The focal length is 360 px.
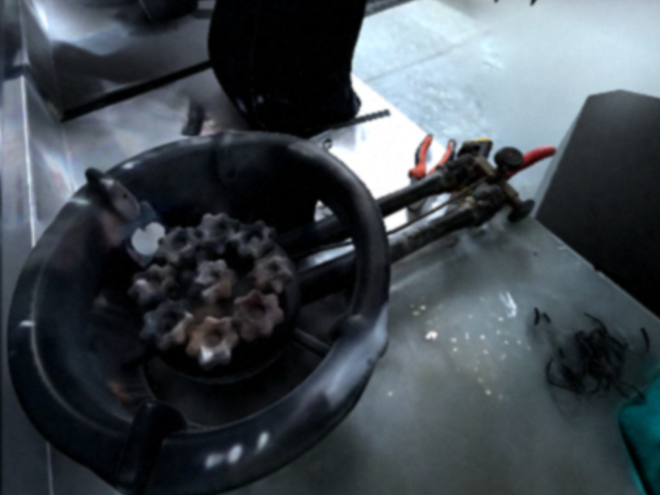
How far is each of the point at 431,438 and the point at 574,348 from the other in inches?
7.45

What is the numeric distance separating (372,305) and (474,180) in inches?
12.61

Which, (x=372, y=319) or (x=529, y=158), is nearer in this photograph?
(x=372, y=319)

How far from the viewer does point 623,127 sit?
89.6 centimetres

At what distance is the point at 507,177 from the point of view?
0.48m

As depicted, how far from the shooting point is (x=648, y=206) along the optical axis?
2.507 ft

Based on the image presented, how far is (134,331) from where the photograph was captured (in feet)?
1.36

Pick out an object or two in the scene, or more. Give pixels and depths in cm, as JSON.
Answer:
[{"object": "thin black scraps", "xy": [592, 345], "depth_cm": 40.2}, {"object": "black gas burner", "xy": [209, 257], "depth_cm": 39.5}]

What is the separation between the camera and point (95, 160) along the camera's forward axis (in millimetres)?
637

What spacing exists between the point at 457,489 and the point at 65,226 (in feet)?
1.48

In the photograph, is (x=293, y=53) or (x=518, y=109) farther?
(x=518, y=109)

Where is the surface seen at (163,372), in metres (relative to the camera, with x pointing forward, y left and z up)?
(0.418, 0.198, -0.147)

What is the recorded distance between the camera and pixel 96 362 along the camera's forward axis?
33.6 centimetres

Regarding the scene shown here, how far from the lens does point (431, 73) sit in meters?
1.49

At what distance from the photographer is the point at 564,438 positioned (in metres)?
0.37

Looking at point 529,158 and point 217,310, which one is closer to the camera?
point 217,310

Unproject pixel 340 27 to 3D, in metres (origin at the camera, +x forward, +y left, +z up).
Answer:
(0.589, -0.016, 0.376)

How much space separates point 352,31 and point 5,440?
70.6 cm
